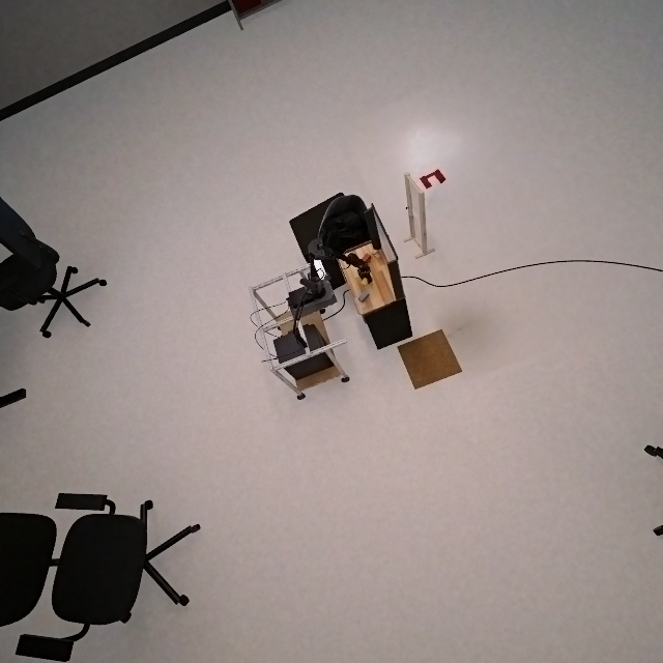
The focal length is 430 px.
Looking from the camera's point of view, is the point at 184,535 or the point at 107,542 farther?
the point at 184,535

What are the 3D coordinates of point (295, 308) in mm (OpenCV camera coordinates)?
(-190, -124, 2307)

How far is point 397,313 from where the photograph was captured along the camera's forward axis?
2.391 metres

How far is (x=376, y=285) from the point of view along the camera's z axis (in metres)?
2.321

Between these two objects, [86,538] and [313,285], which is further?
[86,538]

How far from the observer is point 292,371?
2.475 m

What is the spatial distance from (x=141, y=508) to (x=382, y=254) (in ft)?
6.815

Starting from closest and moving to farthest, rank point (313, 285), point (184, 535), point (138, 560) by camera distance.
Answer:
point (313, 285), point (138, 560), point (184, 535)

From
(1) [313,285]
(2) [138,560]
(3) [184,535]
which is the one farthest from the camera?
(3) [184,535]

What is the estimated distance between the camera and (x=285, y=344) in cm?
238.9

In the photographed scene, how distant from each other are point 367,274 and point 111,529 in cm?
184.6

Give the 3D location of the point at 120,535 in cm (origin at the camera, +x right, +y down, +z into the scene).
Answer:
(-105.9, 102.3, 217.9)

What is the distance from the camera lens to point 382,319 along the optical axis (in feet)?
7.884

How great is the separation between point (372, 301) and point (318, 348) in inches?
14.97

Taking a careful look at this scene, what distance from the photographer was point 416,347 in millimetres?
2690

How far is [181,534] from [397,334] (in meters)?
1.708

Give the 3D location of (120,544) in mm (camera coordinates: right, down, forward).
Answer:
(-1050, 1060, 2160)

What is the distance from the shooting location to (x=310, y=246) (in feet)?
6.528

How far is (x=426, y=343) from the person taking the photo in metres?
2.686

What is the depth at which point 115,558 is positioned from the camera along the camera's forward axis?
84.13 inches

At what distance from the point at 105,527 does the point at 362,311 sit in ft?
5.650

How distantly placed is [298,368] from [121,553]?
1.271m
